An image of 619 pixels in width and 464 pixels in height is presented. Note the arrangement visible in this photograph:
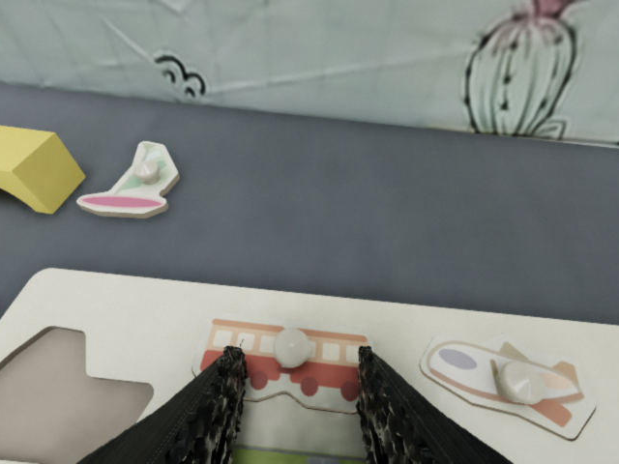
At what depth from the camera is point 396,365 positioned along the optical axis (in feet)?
0.345

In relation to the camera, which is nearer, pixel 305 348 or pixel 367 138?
pixel 305 348

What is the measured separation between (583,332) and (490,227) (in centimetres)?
5.7

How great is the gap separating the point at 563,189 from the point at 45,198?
271 mm

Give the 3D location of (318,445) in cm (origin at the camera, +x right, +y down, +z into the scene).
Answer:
(0.2, 6.3, 9.0)

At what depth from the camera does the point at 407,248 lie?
145 millimetres

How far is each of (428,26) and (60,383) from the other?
22.8 centimetres

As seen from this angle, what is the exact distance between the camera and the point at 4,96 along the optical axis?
0.208 metres

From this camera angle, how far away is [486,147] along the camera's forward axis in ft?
0.652

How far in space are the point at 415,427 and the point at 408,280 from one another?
0.280 feet

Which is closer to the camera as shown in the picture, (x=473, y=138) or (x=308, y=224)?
(x=308, y=224)

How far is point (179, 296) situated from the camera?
0.380 ft

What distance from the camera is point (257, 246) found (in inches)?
5.53

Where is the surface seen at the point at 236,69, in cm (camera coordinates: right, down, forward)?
(-4.7, -10.5, 19.4)

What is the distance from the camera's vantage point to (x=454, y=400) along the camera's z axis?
10.0 cm

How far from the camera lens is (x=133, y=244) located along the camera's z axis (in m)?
0.137

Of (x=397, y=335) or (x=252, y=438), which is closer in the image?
(x=252, y=438)

